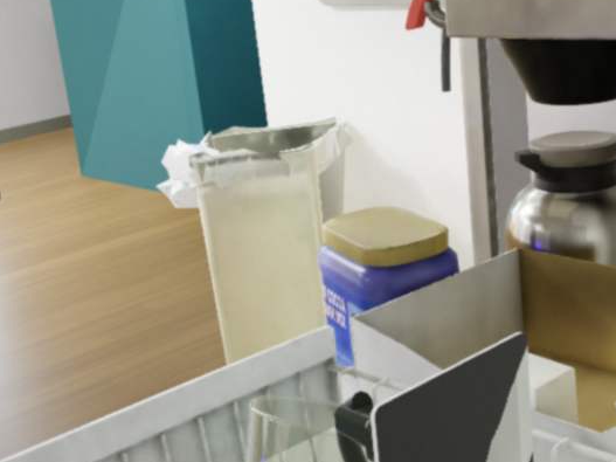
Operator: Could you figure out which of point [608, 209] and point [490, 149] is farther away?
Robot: point [490, 149]
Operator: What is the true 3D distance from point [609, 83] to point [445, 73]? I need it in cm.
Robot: around 18.5 cm
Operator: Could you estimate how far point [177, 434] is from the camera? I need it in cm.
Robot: around 84.7 cm
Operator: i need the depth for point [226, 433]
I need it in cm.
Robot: around 88.0 cm
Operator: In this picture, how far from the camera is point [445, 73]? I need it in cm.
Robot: around 119.0 cm
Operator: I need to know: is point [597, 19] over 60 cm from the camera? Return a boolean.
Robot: true
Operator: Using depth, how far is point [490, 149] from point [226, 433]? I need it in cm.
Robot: around 86.0 cm
